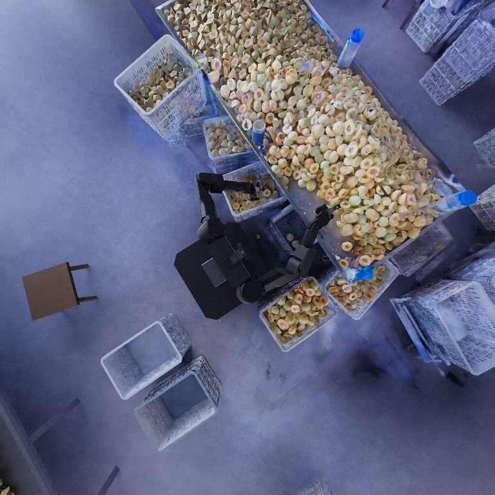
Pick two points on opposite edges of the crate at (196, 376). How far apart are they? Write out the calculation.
Physical size ≈ 43.2 cm
Edges: (163, 380), (195, 429)
Size in the image = √((195 - 163)² + (429 - 380)²) = 59 px
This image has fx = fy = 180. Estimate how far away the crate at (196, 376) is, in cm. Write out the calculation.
Distance = focal length × physical size / size in the image = 180 × 43.2 / 59 = 131.8 cm
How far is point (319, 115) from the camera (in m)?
1.187
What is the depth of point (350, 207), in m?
1.230
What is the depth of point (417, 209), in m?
1.180
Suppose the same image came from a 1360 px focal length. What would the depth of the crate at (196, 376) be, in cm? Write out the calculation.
Distance = focal length × physical size / size in the image = 1360 × 43.2 / 59 = 995.8 cm
